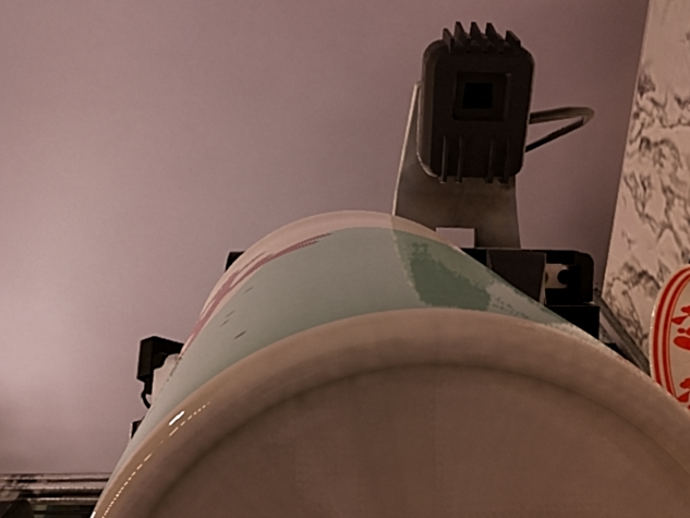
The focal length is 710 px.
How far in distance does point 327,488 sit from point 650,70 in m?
0.672

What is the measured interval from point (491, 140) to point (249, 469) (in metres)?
0.197

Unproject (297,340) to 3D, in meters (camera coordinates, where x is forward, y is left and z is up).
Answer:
(0.066, 0.004, -0.008)

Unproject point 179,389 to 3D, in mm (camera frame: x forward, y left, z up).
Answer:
(74, 17, -14)

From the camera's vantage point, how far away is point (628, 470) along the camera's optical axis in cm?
6.7

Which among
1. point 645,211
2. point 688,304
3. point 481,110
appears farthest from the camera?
point 645,211

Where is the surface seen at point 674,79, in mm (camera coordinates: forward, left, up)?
(601, -278, 152)

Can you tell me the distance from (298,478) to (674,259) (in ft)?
1.990

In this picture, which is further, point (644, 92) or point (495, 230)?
point (644, 92)

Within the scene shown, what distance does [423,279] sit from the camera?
8.4 centimetres

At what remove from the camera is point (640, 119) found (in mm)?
668

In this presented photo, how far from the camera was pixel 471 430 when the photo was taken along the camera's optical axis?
66 millimetres

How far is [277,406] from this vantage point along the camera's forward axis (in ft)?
0.213

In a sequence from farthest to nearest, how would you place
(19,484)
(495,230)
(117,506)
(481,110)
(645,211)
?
(19,484) → (645,211) → (495,230) → (481,110) → (117,506)

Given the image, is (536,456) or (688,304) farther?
(688,304)

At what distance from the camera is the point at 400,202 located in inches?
11.01

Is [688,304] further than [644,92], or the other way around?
[644,92]

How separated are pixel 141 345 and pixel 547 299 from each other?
1.215 ft

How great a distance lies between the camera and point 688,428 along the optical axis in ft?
0.216

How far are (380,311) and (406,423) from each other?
0.011m

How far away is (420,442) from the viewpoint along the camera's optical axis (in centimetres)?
6.6

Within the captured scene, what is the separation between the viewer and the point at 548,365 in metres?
0.065

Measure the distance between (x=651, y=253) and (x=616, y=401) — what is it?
634 millimetres
